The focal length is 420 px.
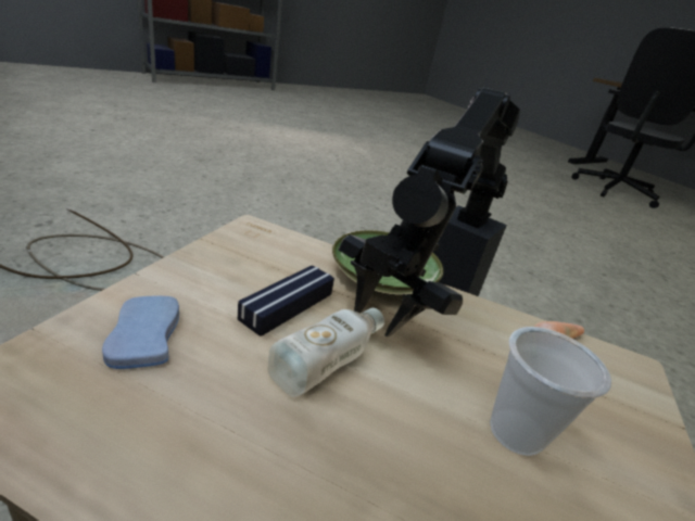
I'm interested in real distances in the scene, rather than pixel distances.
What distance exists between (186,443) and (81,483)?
0.091 m

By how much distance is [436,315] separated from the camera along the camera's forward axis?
69.7 cm

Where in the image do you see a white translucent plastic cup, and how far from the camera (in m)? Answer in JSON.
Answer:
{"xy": [567, 377], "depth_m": 0.492}

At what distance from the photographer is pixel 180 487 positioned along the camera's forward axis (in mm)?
391

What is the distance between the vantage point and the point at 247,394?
495mm

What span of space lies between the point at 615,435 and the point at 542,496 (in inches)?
6.46

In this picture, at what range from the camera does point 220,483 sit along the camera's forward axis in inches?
15.78

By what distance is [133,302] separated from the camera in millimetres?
570

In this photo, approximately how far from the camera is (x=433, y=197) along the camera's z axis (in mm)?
480

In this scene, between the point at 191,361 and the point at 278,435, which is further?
the point at 191,361

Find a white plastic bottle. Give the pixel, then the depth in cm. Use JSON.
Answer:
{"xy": [321, 341], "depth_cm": 51.0}

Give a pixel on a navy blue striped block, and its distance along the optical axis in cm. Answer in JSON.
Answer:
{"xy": [267, 312], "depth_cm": 57.7}

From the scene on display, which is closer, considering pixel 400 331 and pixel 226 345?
pixel 226 345

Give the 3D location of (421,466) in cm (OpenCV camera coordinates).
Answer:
(8.0, 22.0, 45.3)

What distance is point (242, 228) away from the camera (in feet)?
2.755

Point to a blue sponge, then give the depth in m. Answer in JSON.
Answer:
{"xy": [141, 347], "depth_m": 0.504}

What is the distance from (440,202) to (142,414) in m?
0.395

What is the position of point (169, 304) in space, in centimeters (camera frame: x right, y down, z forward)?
(-24.2, 6.0, 57.9)

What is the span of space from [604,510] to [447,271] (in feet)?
2.269

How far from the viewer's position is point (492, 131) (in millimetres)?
744

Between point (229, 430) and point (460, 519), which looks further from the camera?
point (229, 430)
